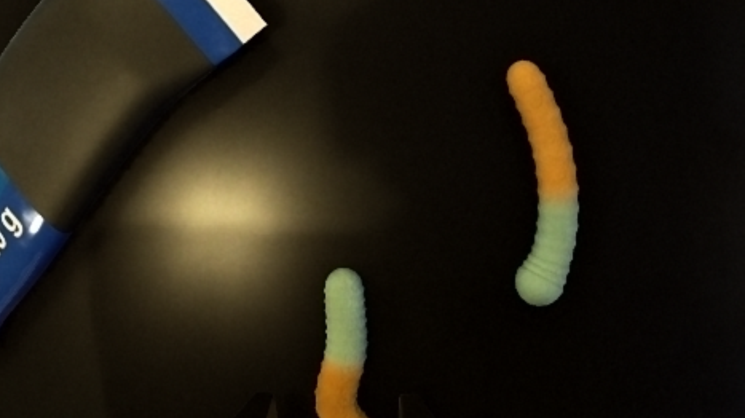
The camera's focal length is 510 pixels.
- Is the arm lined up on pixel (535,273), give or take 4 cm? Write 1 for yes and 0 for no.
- 0
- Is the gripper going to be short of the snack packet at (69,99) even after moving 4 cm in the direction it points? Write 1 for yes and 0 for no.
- 0
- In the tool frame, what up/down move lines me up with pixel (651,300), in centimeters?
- up by 1.5 cm
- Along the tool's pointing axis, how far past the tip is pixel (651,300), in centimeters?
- approximately 1.9 cm
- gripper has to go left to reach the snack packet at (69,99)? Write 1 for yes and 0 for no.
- 1
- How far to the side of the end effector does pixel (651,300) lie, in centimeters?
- right by 8.5 cm
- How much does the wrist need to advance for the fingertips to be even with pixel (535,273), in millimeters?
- approximately 13 mm
